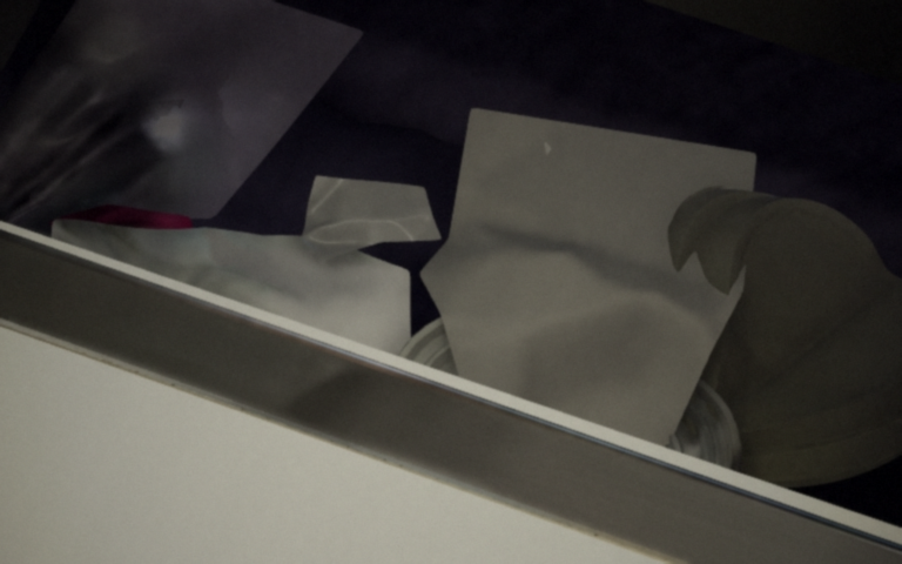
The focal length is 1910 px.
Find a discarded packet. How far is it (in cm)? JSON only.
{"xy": [355, 207], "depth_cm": 59.2}
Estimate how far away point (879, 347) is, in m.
0.571
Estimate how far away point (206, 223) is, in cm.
72.8
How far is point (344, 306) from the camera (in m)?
0.580
